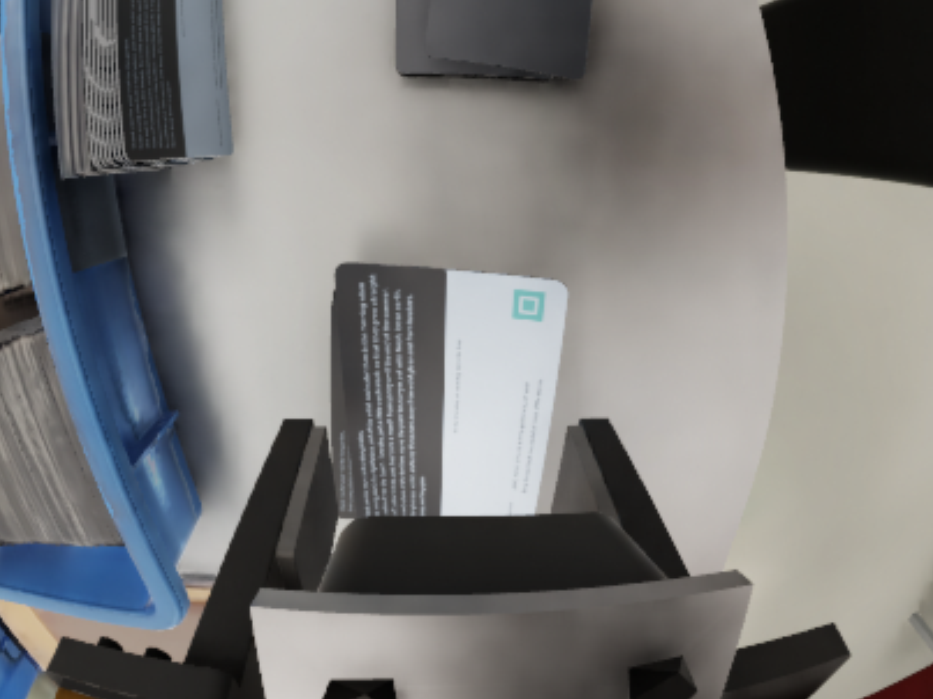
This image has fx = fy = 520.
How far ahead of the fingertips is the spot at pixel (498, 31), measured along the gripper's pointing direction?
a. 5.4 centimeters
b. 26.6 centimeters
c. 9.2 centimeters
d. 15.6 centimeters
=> c
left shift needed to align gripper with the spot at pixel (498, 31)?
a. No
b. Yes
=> a
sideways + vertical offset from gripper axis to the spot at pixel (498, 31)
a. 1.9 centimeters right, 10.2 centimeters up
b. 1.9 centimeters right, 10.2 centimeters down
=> a
